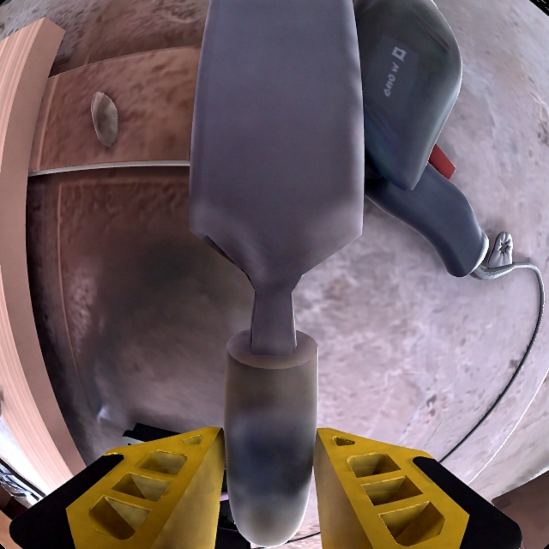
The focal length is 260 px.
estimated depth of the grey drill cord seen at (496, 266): 17.6 cm
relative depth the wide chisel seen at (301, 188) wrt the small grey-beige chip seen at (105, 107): -6.9 cm
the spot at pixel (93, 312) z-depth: 20.0 cm
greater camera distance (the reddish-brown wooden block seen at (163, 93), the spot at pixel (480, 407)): the spot at pixel (480, 407)
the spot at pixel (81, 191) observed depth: 17.2 cm
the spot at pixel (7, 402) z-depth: 16.5 cm
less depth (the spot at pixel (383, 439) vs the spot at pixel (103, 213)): the spot at pixel (103, 213)
